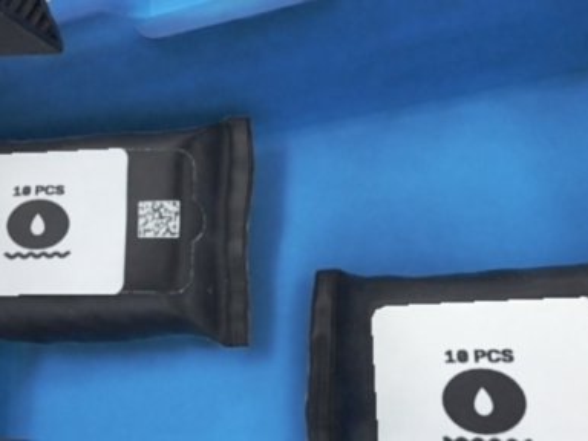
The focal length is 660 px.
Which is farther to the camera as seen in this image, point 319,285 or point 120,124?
point 120,124

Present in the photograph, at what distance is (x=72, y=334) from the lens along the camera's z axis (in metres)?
0.241

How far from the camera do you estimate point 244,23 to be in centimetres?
21.8

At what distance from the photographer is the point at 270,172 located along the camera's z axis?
0.265 metres

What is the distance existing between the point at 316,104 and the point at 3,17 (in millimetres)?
132

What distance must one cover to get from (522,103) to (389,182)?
5.5 centimetres

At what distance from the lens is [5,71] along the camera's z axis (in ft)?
0.778

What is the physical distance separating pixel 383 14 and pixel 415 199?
0.068 metres

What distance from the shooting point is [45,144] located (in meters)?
0.246

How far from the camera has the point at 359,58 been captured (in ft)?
0.757

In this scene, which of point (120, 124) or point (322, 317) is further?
point (120, 124)

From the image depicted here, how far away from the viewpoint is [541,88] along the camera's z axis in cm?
24.1

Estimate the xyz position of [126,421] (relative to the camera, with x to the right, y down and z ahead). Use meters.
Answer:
(-0.065, 0.078, 0.253)

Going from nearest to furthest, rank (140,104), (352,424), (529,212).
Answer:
(352,424) < (529,212) < (140,104)

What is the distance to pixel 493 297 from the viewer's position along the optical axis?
0.644 ft

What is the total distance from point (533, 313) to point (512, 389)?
2.2 centimetres

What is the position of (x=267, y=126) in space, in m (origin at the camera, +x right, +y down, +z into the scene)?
(-0.011, -0.038, 0.263)
